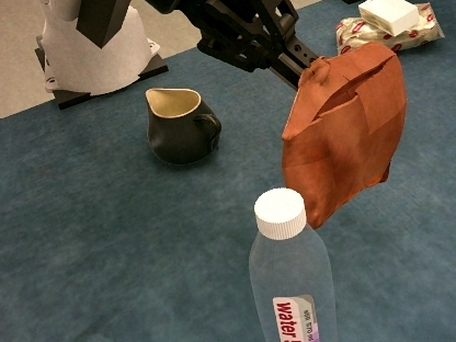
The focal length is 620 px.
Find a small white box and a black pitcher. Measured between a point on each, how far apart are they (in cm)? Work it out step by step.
Small white box: at (395, 20), depth ≈ 85.9 cm
Black pitcher: at (181, 137), depth ≈ 73.6 cm
Difference in the image plane ≈ 32.3 cm
Depth difference = 85.9 − 73.6 = 12.3 cm
Total distance = √(difference in the image plane² + depth difference²) = √(32.3² + 12.3²) = 34.6 cm
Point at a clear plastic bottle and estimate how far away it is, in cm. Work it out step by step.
Position in the image: (280, 291)
Edge pixels: (254, 296), (333, 286)
Size in the image = √((333 − 254)² + (296 − 286)²) = 80 px
Physical size ≈ 5.3 cm
Distance from the camera = focal length × physical size ÷ size in the image = 620 × 5.3 ÷ 80 = 41.1 cm
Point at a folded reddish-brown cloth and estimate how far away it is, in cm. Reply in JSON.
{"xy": [329, 105], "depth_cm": 49.3}
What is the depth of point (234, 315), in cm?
58.3
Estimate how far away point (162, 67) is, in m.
0.947
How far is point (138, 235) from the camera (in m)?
0.683
